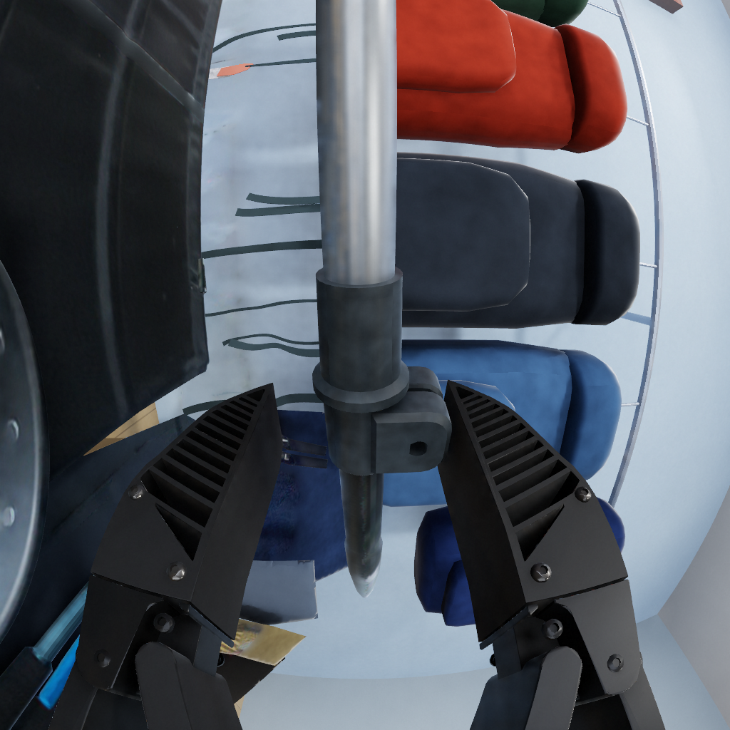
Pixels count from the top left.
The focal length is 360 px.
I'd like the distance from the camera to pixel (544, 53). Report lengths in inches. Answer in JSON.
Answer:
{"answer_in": 15.5}
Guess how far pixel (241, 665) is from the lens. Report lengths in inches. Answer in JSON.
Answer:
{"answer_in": 29.3}
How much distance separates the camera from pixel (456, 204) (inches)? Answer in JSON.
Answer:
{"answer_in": 17.0}
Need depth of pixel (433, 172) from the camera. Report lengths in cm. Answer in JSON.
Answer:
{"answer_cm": 42.1}
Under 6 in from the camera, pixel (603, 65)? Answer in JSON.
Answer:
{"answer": false}
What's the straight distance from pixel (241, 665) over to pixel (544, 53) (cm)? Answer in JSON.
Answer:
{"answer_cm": 162.6}
